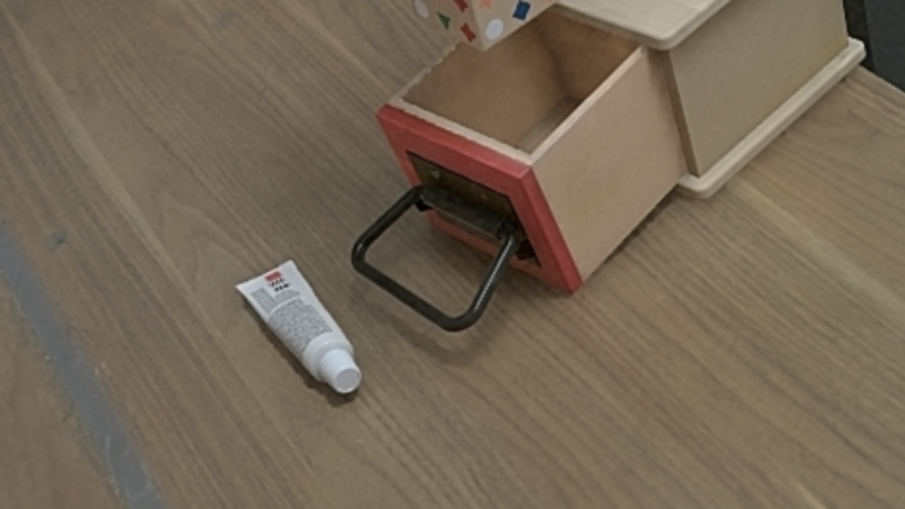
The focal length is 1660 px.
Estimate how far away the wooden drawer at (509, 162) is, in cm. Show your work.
Real size ≈ 14.2 cm
Endpoints: (417, 76), (607, 254)
Apparent size = √((607 − 417)² + (254 − 76)²) = 260 px
Depth = focal length × real size ÷ apparent size = 1660 × 14.2 ÷ 260 = 90.7 cm
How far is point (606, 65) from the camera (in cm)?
93.0
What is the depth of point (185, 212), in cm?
102.3
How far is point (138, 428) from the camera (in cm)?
87.9
